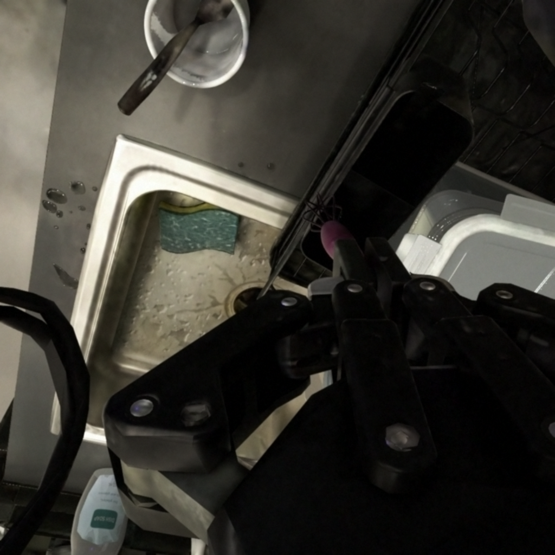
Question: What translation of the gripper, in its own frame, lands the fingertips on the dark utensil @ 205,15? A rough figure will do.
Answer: Left by 8cm / up by 9cm / forward by 26cm.

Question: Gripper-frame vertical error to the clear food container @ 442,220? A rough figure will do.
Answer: Down by 4cm.

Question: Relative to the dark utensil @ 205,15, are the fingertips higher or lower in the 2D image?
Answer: Lower.

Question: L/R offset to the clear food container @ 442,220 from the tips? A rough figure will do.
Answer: Right by 9cm.

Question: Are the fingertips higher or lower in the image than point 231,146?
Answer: Lower.

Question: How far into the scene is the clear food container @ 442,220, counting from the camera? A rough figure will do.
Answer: 33cm.

